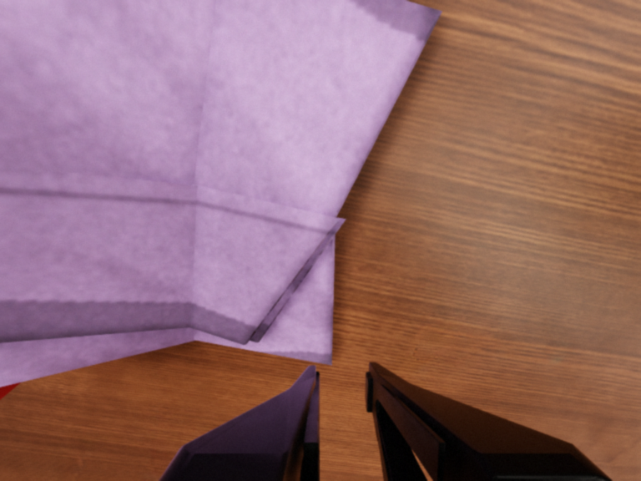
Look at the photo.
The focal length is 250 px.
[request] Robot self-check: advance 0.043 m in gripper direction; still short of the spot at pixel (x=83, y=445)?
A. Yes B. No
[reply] A.
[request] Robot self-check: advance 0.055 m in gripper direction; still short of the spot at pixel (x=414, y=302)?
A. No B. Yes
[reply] A.
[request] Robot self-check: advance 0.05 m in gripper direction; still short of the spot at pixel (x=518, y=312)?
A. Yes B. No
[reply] B.
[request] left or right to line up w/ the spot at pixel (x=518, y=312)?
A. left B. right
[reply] B.
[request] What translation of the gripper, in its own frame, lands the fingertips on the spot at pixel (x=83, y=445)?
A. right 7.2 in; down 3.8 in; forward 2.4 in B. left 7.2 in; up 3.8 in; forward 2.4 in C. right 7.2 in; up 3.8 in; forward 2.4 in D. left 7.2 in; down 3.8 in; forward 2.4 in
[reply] D.
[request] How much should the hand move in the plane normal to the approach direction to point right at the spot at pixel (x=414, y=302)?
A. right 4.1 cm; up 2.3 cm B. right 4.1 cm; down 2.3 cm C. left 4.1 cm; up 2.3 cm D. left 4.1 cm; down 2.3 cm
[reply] A.
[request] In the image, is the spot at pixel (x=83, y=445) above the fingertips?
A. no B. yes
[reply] A.
